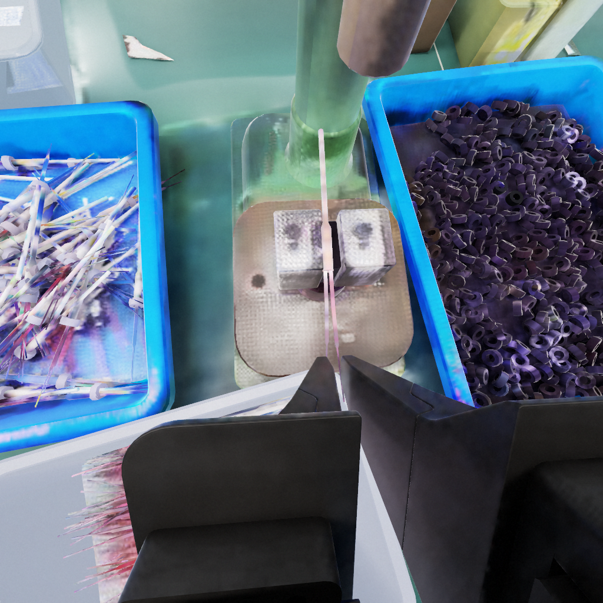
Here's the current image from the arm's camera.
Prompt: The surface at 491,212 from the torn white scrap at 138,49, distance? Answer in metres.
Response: approximately 0.334 meters

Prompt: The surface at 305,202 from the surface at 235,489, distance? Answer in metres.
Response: approximately 0.168 meters

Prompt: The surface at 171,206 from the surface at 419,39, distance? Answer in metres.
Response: approximately 0.270 meters

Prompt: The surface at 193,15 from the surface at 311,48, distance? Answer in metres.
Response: approximately 0.242 meters

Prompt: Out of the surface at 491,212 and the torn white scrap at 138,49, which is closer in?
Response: the surface at 491,212

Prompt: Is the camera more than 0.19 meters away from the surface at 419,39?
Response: yes

